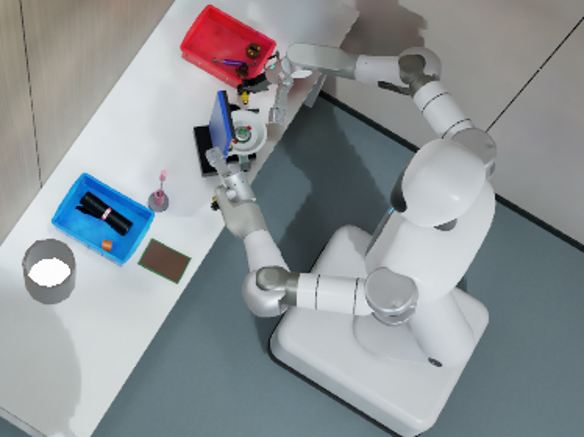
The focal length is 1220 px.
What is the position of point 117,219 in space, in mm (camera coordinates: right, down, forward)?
(-491, 3, 3416)

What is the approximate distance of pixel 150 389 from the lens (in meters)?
3.97

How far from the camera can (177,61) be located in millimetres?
3650

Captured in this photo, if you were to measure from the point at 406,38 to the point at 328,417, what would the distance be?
126.0 centimetres

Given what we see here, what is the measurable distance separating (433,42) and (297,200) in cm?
81.2

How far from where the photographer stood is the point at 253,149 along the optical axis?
346.3 centimetres

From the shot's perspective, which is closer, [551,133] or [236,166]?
[236,166]

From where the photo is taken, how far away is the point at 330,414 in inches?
159.08

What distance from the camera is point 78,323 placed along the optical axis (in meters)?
3.35

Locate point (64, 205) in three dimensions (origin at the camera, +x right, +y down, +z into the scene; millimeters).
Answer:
(-635, -37, 3377)

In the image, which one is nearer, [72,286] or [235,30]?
[72,286]

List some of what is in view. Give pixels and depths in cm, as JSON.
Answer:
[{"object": "black roll", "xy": [121, 227], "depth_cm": 341.3}, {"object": "red box", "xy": [208, 30], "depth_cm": 369.4}, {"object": "blue rectangular panel", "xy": [222, 120], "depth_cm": 332.3}, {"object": "blue box", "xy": [72, 219], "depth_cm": 343.9}]

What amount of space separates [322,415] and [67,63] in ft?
5.29

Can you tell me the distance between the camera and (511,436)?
411.9cm

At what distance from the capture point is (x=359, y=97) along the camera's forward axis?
4.27 metres

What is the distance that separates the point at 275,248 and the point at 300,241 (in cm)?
113.9

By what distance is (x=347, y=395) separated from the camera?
12.761 ft

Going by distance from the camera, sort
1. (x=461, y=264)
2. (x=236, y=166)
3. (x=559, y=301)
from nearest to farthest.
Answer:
(x=461, y=264) → (x=236, y=166) → (x=559, y=301)
